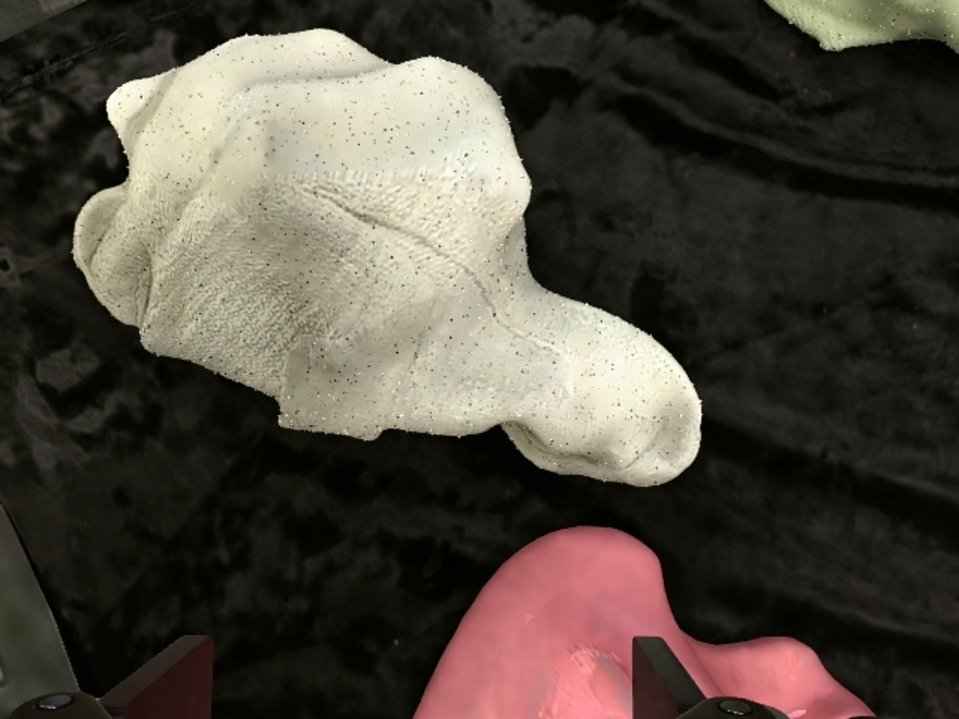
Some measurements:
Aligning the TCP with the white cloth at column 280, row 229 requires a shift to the left.
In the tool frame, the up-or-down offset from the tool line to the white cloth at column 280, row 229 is 11.0 centimetres up.
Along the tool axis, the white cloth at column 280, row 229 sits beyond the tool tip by 5.3 centimetres.
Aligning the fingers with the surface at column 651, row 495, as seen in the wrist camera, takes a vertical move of 2.0 centimetres up.
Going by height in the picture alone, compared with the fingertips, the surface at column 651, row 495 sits higher.
